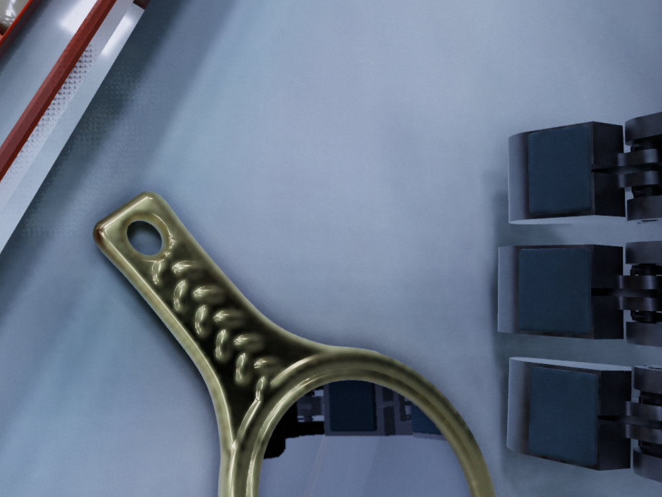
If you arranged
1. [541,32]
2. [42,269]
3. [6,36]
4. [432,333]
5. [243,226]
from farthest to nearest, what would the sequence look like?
1. [6,36]
2. [541,32]
3. [432,333]
4. [243,226]
5. [42,269]

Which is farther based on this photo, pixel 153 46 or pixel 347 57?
pixel 347 57

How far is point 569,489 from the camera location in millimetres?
165

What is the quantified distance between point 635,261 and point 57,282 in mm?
137

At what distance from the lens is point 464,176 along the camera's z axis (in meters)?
0.166

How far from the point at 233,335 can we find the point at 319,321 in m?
0.026

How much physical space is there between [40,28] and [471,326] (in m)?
0.438

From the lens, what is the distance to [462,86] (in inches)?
6.78

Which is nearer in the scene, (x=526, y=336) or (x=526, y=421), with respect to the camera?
(x=526, y=421)

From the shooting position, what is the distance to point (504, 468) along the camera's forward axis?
0.505 feet

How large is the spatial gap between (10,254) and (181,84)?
0.176ft

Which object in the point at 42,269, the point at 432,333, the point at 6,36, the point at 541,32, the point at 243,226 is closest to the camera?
the point at 42,269

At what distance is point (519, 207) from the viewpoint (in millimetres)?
147

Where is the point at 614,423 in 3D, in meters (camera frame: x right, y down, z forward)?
(0.071, 0.044, 0.134)

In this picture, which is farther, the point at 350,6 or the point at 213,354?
the point at 350,6

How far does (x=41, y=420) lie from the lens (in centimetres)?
10.3

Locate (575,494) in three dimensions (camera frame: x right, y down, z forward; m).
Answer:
(0.076, 0.076, 0.165)

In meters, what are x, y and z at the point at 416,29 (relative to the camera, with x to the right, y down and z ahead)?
(0.027, -0.068, 0.167)

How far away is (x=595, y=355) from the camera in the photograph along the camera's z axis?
181mm

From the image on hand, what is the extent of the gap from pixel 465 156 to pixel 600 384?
76 mm

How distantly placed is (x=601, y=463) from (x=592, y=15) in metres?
0.173

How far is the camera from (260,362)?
0.382 feet

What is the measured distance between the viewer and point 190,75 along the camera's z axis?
0.423ft
